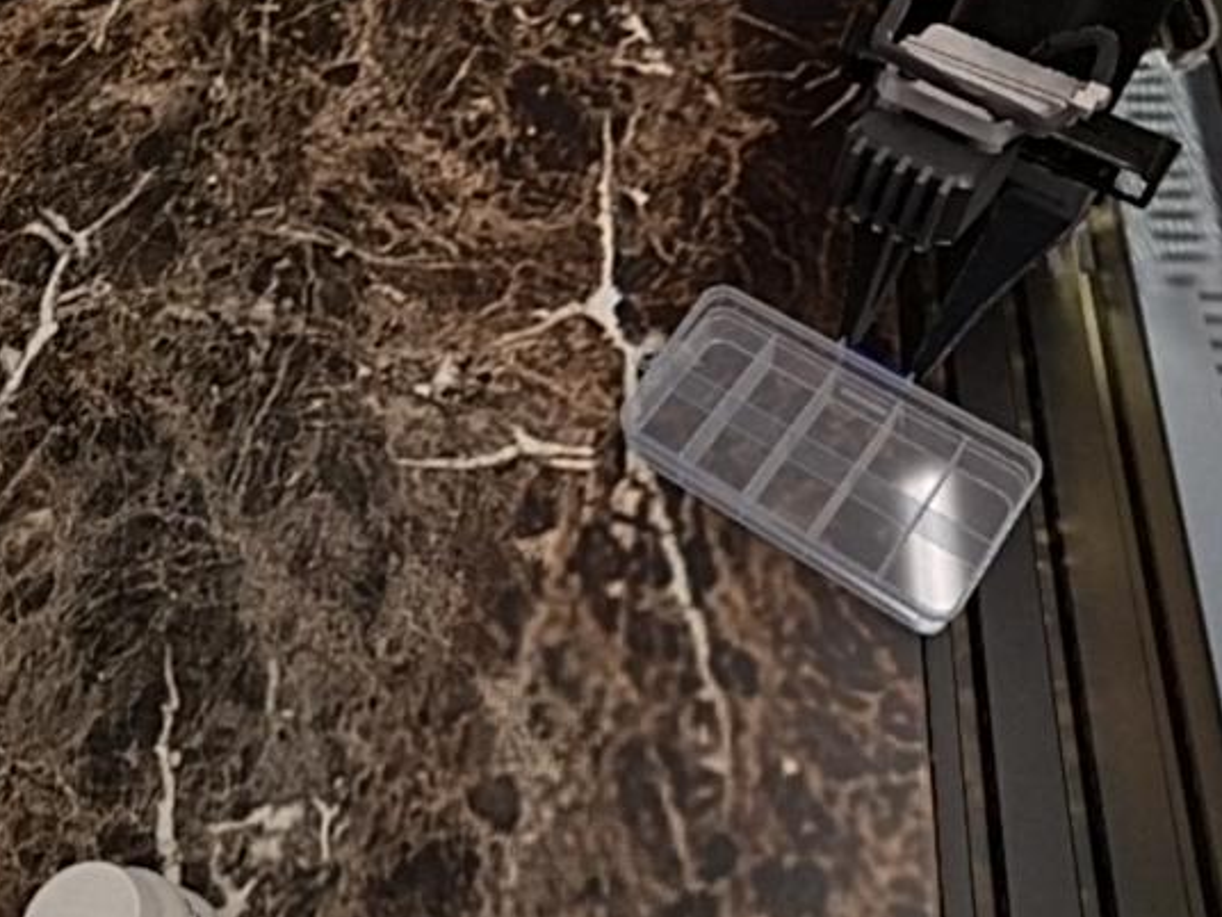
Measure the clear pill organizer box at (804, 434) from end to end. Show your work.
Actual span: about 12.7 cm
Edge pixels: (663, 347), (995, 552)
Span in the image = sqrt((995 - 663)^2 + (552 - 347)^2) = 390 px
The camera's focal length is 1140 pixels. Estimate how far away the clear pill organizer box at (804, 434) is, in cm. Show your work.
Depth = focal length * actual span / span in the image = 1140 * 12.7 / 390 = 37.1 cm
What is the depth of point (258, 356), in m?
0.434
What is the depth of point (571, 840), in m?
0.337
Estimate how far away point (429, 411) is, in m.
0.419
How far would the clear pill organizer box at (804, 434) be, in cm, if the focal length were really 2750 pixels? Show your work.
Depth = focal length * actual span / span in the image = 2750 * 12.7 / 390 = 89.6 cm
